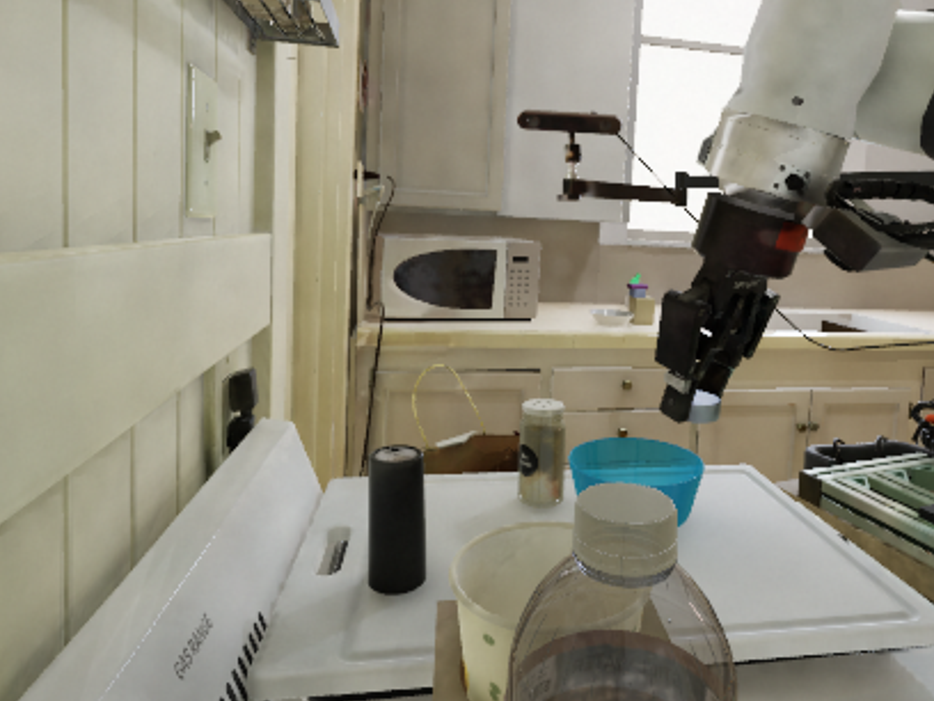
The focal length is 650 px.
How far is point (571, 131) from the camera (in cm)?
109.6
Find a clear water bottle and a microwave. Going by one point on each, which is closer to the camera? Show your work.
Clear water bottle: pixel (653, 649), depth ≈ 15.7 cm
Microwave: pixel (436, 285), depth ≈ 191.1 cm
Depths: 15.7 < 191.1
Closer: clear water bottle
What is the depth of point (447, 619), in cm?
32.1
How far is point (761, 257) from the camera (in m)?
0.441
